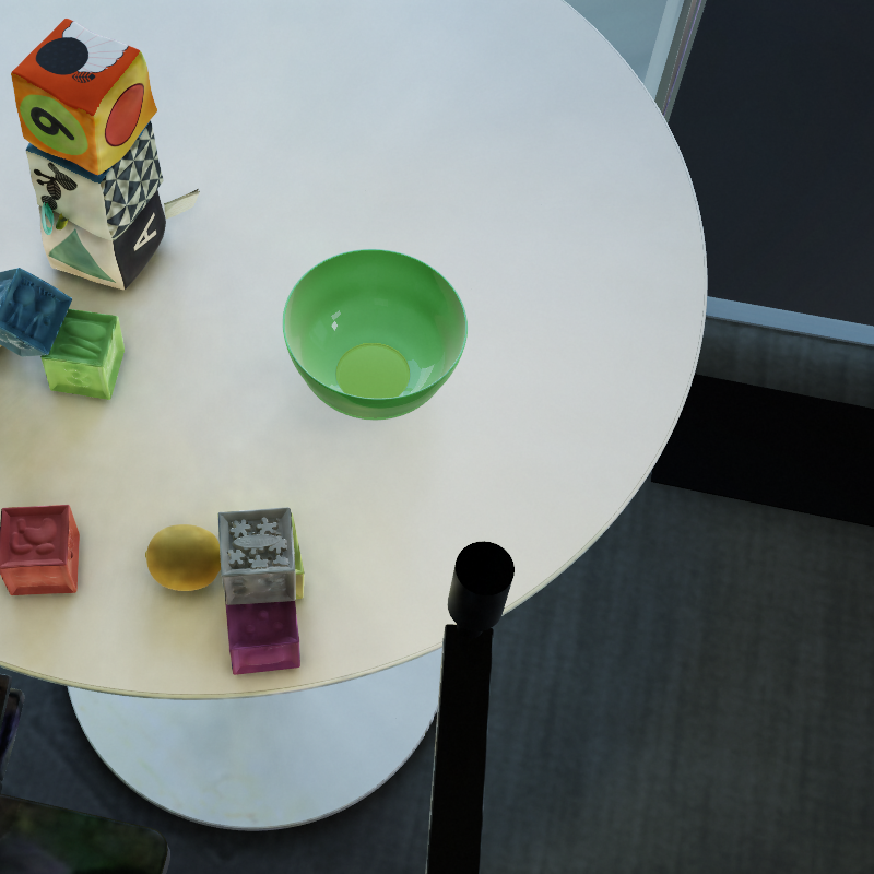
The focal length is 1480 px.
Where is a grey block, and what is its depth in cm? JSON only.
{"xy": [245, 544], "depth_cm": 110.6}
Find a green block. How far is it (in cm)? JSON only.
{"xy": [72, 370], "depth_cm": 126.5}
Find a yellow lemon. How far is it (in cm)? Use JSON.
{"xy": [197, 563], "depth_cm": 116.7}
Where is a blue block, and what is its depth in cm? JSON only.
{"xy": [11, 320], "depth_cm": 122.6}
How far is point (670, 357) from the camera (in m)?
1.321
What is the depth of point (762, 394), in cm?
253.8
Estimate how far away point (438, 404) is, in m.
1.294
